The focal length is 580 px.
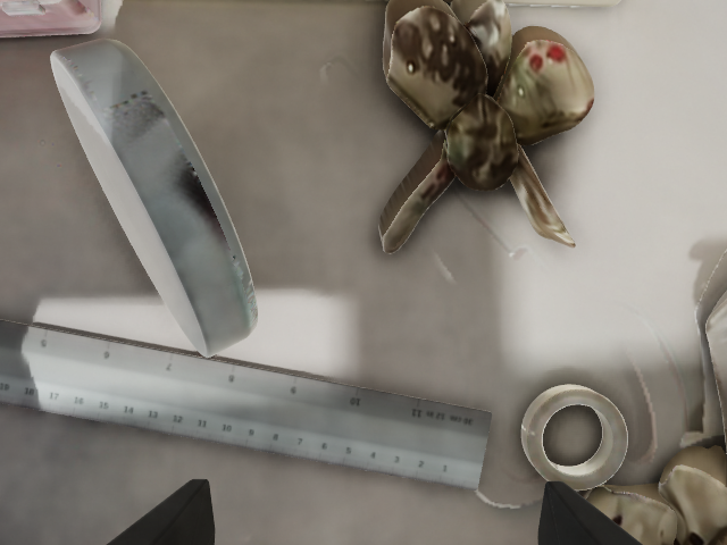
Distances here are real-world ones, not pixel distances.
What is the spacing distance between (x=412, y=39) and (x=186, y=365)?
6.11 inches

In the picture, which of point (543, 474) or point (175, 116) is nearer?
point (175, 116)

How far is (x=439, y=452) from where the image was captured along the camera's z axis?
0.772 feet

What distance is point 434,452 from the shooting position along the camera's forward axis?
23.5 cm

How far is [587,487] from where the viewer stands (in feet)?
0.741

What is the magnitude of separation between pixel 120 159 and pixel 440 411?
6.09 inches

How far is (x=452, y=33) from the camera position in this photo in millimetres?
221

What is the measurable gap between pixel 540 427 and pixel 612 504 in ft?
0.156

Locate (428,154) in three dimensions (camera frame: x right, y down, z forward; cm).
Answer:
(2.7, -4.8, 23.5)

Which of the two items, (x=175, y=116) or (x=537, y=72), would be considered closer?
(x=175, y=116)

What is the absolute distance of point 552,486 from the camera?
0.319 feet

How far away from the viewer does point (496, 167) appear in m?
0.226

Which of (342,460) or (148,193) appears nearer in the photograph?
(148,193)

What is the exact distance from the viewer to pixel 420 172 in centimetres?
23.3

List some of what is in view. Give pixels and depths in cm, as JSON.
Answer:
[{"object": "steel ruler", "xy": [328, 413], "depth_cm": 23.6}, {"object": "round grey mirror", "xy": [139, 116], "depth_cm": 14.3}, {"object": "glossy brown ornament", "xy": [550, 97], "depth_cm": 23.0}]

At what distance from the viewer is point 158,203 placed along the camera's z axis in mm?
142

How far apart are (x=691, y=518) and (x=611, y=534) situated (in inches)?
6.98

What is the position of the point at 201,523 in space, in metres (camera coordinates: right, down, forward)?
(-0.027, 0.042, 0.099)
